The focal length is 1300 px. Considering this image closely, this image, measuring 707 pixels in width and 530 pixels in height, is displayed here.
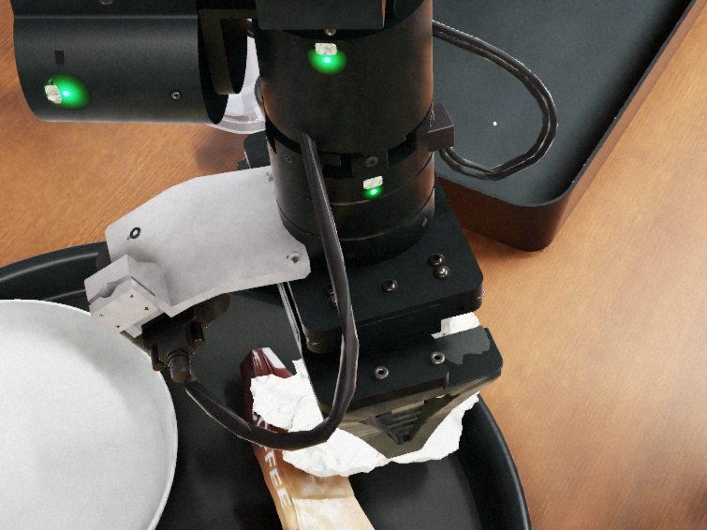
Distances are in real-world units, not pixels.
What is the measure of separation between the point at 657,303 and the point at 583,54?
0.598 feet

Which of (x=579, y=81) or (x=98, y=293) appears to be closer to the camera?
(x=98, y=293)

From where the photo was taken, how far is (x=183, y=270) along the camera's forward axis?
46.3 cm

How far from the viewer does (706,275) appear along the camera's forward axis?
2.154ft

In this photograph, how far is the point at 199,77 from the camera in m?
0.397

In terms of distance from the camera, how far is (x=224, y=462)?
0.601m

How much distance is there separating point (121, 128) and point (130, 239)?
284 mm

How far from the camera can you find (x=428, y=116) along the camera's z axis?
431mm

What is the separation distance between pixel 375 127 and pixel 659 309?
0.931ft

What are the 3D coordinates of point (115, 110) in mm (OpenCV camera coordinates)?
(-76, -49, 412)

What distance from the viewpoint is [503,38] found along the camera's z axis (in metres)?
0.774

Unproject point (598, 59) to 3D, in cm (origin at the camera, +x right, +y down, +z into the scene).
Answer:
(14.2, -11.9, 75.8)

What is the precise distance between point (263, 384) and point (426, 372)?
14.2 centimetres

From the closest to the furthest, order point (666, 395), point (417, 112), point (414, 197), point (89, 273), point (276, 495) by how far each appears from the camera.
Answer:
point (417, 112), point (414, 197), point (276, 495), point (666, 395), point (89, 273)

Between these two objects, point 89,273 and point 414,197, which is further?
point 89,273

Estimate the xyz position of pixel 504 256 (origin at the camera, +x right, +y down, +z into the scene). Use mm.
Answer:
(78, -5, 673)

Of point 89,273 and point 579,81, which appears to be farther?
point 579,81

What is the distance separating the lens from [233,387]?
62.7 cm

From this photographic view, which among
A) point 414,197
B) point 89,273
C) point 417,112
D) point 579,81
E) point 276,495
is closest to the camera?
point 417,112

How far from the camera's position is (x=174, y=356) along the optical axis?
1.501 feet

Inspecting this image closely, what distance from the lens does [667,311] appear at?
0.644 m

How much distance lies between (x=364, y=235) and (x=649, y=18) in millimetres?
396

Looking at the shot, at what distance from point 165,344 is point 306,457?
0.122 meters
